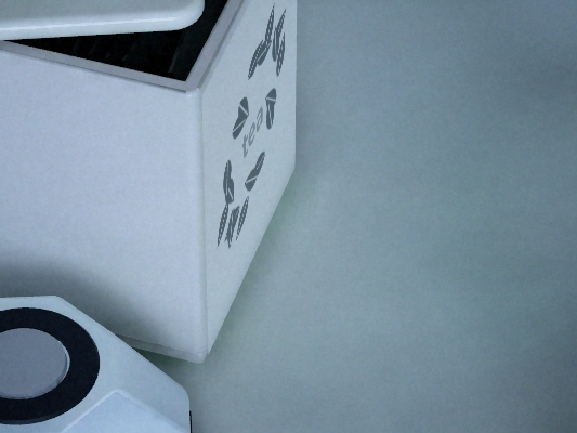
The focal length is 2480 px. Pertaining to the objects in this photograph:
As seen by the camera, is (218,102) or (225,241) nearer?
(218,102)

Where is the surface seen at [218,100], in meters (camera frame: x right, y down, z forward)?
(-0.015, -0.025, 0.524)

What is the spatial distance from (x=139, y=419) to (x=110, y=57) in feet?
0.254

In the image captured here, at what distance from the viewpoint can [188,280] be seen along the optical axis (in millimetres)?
547

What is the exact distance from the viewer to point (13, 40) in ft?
1.716

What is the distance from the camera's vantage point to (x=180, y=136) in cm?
51.7

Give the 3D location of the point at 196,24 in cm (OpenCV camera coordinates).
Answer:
(-2.0, -4.1, 52.8)

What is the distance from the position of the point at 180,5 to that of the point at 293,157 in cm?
9.6

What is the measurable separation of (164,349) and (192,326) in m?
0.013

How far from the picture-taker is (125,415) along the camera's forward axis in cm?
52.6

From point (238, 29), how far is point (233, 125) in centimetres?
2.4

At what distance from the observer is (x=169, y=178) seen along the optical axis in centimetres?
52.7

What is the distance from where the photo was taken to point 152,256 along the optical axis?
546 mm

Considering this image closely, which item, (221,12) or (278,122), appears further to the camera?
(278,122)

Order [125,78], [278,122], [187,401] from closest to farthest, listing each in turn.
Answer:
[125,78], [187,401], [278,122]

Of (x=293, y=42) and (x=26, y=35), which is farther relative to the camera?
(x=293, y=42)

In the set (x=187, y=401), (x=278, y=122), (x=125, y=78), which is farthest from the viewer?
(x=278, y=122)

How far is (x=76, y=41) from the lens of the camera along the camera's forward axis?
52.1cm

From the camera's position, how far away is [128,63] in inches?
20.38

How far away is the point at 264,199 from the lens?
587 millimetres

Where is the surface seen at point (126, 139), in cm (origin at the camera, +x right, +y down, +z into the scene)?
(-3.4, -1.6, 52.2)

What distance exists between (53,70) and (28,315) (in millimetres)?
57

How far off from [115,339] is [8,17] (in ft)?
0.241
